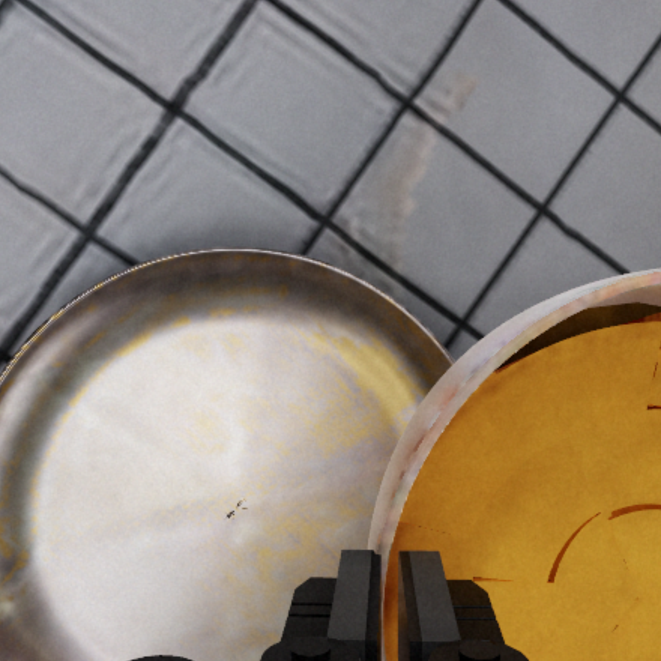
depth of the spot at pixel [568, 245]
Measure in millimetres. Write numbers in words.
Two hundred fifty-one millimetres.
How far away does the spot at pixel [108, 8] sit from the point where this was shot (millimetres)? Write numbers in words.
Two hundred twenty-seven millimetres.
Seen from the camera, which is farther off, the spot at pixel [473, 17] or the spot at pixel [604, 488]?
The spot at pixel [473, 17].
distance camera the spot at pixel [99, 412]
Measure in millimetres. Write numbers in words.
Two hundred thirty-three millimetres.
Out of the spot at pixel [544, 562] and the spot at pixel [349, 229], which one is the farther away?
The spot at pixel [349, 229].
